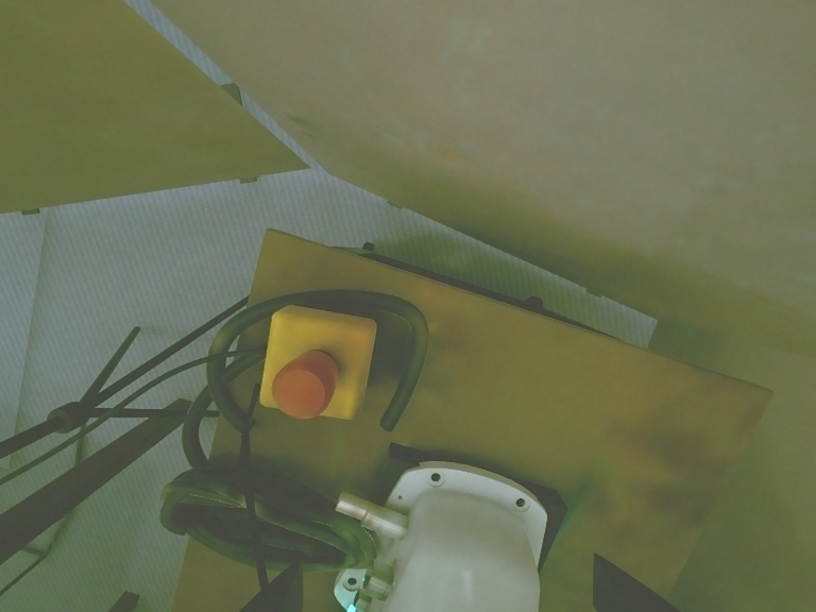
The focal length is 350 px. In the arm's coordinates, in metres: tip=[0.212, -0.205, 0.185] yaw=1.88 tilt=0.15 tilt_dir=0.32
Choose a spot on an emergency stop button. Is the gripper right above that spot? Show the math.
Emergency stop button: at (318, 374)
Where the gripper would land: (418, 354)
Error right in the image ≈ -0.063 m
Error up in the image ≈ 0.018 m (measured in the arm's xy plane; from this camera angle, the point appears below the landing spot)
Image right, in the arm's axes = (cos(yaw), sin(yaw)) = (cos(1.88), sin(1.88)) = (-0.304, 0.953)
Image up, in the arm's axes = (-sin(yaw), cos(yaw)) = (-0.953, -0.304)
Move = error right × image right + error up × image up = -0.063 × (-0.304, 0.953) + 0.018 × (-0.953, -0.304) = (0.002, -0.066) m
Goal = tip + move = (0.212, -0.205) + (0.002, -0.066) = (0.214, -0.271) m
Distance to move = √(0.002² + (-0.066)²) = 0.066 m
Lined up (within 0.02 m)? 0.066 ≥ 0.02, so no
